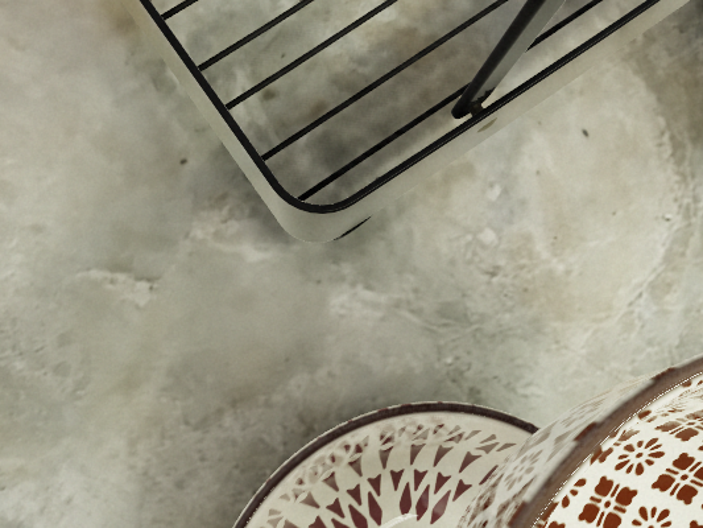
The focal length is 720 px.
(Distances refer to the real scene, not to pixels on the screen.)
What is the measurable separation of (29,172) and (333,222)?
0.116m

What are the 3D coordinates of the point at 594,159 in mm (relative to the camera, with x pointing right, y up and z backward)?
(87, 37, -252)

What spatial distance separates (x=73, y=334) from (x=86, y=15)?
108mm

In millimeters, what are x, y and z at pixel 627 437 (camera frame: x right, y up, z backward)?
(52, -33, -134)

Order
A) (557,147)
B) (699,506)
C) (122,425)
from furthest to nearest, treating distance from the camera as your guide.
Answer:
(557,147) > (122,425) > (699,506)

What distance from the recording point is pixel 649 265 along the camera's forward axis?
24.9 cm

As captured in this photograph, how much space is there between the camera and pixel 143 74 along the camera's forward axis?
0.245 m

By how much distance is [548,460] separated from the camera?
0.300ft

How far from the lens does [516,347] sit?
0.794ft

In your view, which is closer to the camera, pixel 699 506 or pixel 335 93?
pixel 699 506

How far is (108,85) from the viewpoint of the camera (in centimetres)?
24.4

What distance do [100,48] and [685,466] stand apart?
0.216 m

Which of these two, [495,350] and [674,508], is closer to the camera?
[674,508]

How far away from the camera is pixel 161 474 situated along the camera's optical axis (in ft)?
0.752

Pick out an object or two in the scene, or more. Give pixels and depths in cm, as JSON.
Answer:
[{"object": "black dish rack", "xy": [305, 223], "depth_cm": 18.6}]

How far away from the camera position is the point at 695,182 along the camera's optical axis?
25.4 centimetres

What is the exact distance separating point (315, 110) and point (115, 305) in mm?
93

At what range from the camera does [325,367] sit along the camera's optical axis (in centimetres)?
23.7
